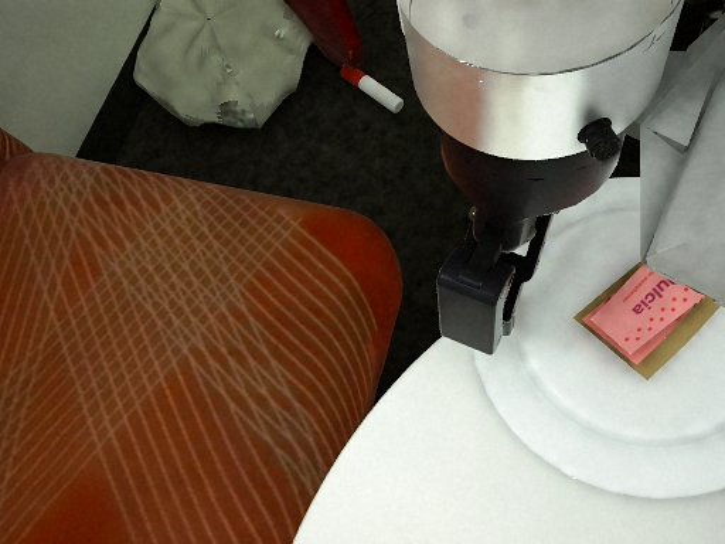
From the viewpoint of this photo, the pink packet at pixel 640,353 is 389 mm away.
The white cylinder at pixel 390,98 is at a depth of 1345 mm.
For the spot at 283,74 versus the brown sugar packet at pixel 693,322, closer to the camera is the brown sugar packet at pixel 693,322.
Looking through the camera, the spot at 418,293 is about 1216 mm away.
